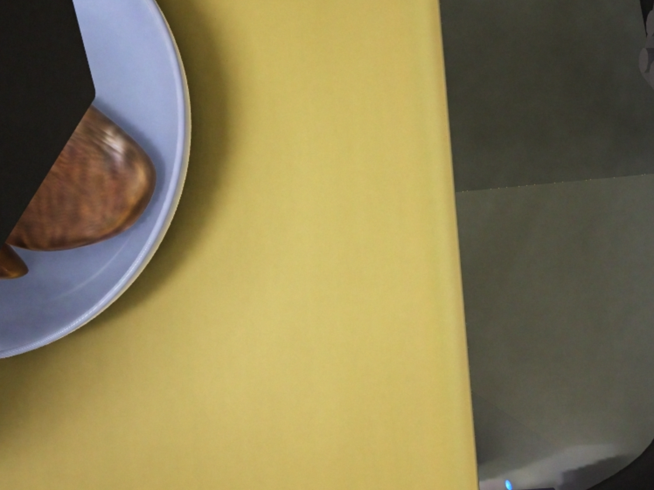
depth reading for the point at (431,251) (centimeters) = 33.4
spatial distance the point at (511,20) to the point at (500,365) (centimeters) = 49.2
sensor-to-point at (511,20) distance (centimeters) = 105.6
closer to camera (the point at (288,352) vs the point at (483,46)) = point at (288,352)
